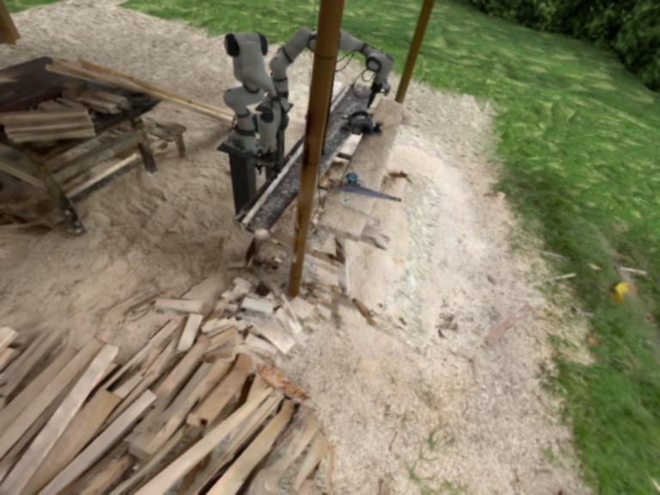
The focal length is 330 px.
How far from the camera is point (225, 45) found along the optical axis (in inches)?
64.21

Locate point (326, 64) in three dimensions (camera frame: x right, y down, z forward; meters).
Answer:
(-0.014, -0.659, 1.190)

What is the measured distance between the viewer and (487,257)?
3.00 metres

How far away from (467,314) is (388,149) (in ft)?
4.57

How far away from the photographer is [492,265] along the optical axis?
9.663 feet

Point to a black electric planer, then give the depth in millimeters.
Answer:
(362,124), 2479 millimeters

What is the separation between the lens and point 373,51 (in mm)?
2219

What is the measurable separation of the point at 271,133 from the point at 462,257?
2.09 metres

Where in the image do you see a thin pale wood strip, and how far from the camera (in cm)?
(296, 154), 221.4 cm

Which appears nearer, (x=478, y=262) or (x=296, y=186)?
(x=296, y=186)

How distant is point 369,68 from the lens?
218.8cm

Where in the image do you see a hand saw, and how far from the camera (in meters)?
(333, 183), 2.059 meters

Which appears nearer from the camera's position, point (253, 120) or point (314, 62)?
point (314, 62)

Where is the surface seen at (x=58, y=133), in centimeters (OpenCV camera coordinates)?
(-150.8, -63.1, 183.0)

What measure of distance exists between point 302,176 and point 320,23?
0.61 meters

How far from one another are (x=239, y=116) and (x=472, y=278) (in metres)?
2.21

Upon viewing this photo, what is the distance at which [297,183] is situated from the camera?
205.0 cm

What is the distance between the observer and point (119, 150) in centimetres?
234.3

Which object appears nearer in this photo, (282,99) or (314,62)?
(314,62)

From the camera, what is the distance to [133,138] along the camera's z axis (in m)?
2.42
